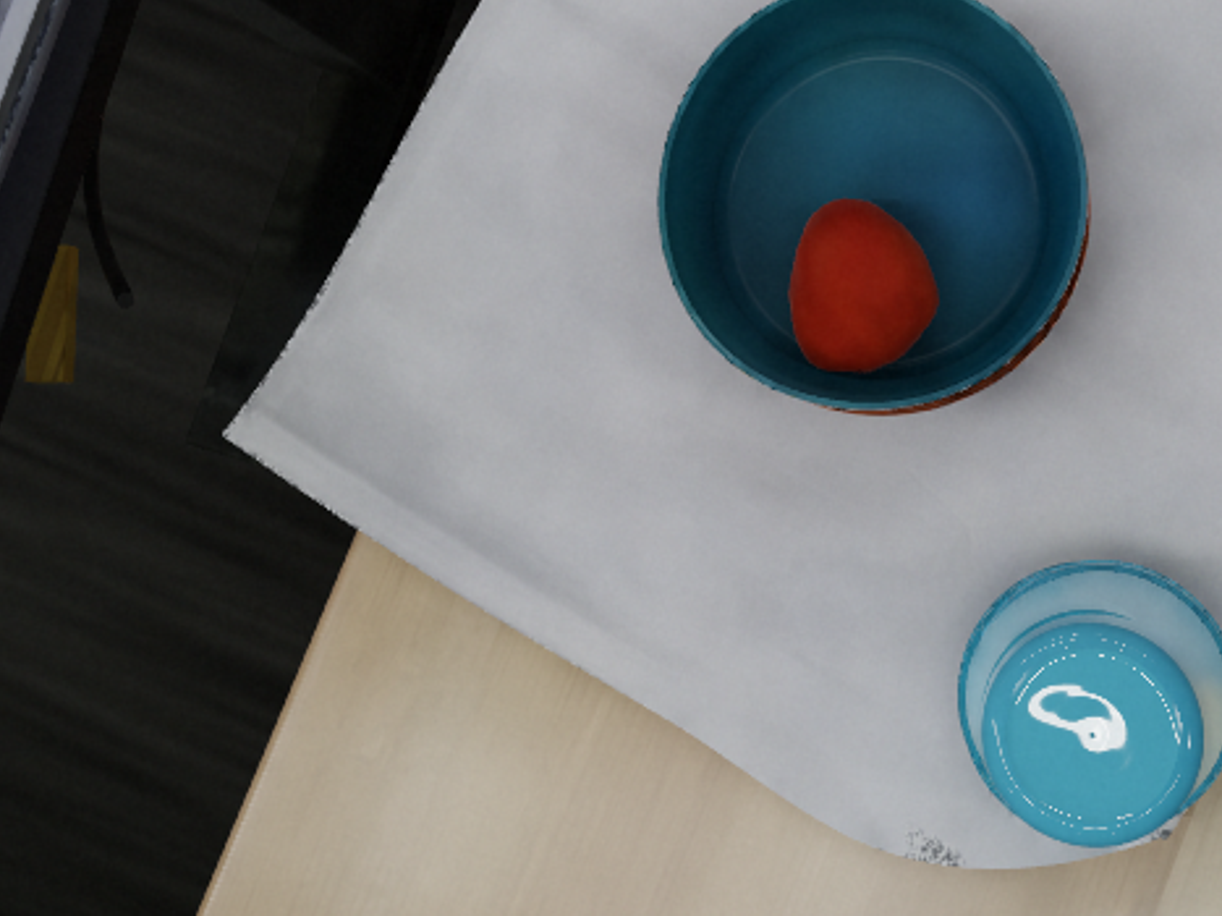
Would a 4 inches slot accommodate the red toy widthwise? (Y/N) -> Y
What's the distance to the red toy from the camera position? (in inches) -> 30.3 inches
